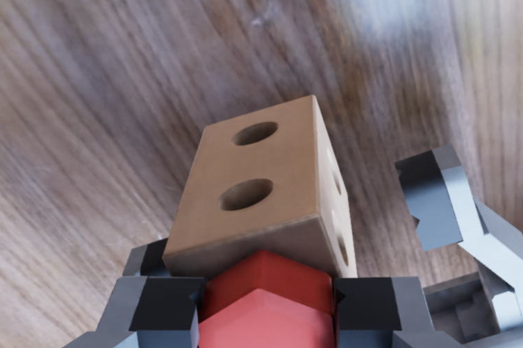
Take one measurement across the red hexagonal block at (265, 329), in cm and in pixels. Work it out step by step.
Physical size: about 2.2 cm
Endpoints: (199, 335), (334, 324)
Size in the image = sqrt((334 - 199)^2 + (335 - 324)^2) = 135 px
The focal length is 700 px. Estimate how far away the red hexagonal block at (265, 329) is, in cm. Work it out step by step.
Depth = focal length * physical size / size in the image = 700 * 2.2 / 135 = 11.4 cm
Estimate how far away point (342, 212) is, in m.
0.16
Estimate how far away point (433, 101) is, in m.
0.33
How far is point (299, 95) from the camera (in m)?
0.32
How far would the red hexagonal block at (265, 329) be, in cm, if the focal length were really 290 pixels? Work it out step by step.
Depth = focal length * physical size / size in the image = 290 * 2.2 / 135 = 4.7 cm
